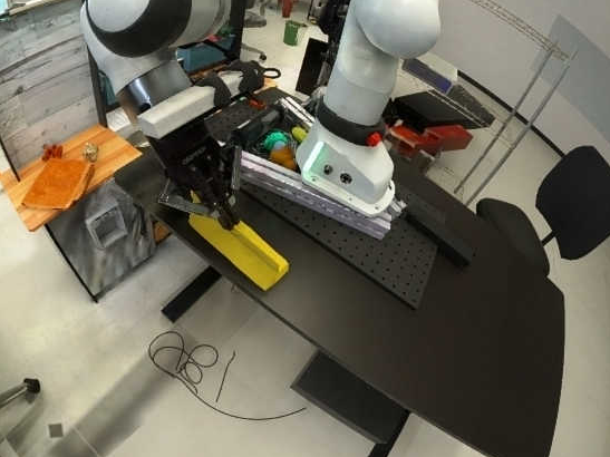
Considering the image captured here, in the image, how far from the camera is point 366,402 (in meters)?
0.966

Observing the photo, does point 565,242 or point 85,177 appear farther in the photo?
point 565,242

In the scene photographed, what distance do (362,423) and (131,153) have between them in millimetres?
1163

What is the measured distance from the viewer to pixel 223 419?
3.029 ft

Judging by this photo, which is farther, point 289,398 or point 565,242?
point 565,242

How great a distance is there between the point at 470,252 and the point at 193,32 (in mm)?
687

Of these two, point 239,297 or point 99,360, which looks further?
point 239,297

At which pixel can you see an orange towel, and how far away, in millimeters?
(49, 186), 602 millimeters

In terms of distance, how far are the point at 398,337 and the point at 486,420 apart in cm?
27.7

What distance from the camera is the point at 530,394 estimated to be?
0.514 m

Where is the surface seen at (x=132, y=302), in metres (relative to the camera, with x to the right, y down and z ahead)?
(-0.681, 0.305, 1.063)

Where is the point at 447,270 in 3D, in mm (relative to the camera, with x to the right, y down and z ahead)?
(329, 95, 651)

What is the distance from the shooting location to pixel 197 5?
0.198 metres

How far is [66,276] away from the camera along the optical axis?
3.315 ft

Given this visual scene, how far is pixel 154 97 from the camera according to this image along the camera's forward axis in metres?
0.280

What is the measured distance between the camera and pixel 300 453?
36.35 inches

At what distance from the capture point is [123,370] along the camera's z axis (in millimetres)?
900

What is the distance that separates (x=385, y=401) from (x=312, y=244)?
30.80 inches
